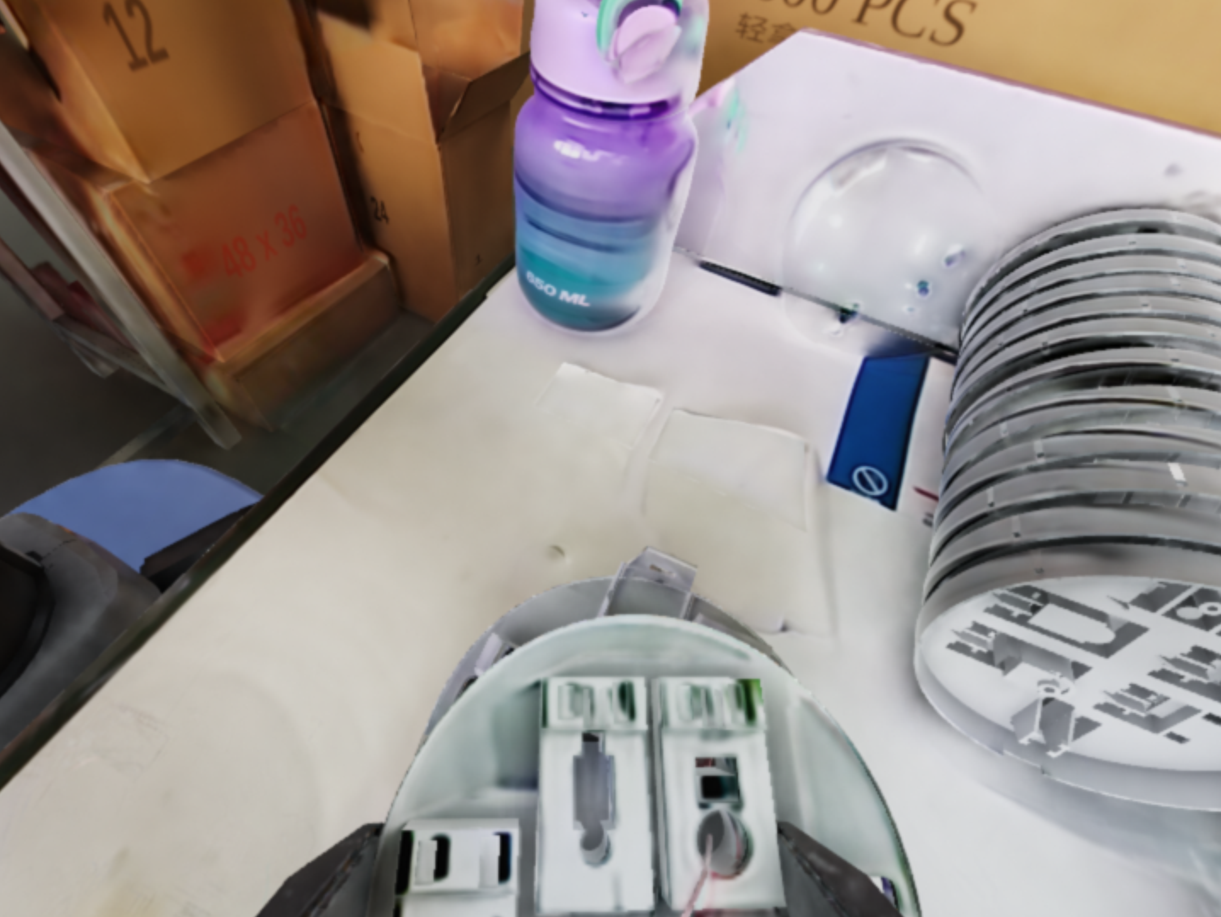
I'm wondering how far the grey round housing at [1172, 599] is from the purple water bottle at [621, 211]. In inches, please. Leave out the unit. Answer: 9.1
Measure the width of the purple water bottle at [621, 211] from the image. In inches, please. Leave out the unit. Answer: 3.3
Which is farther from the spot the photo was taken from, the purple water bottle at [621, 211] or the grey round housing at [1172, 599]? Answer: purple water bottle
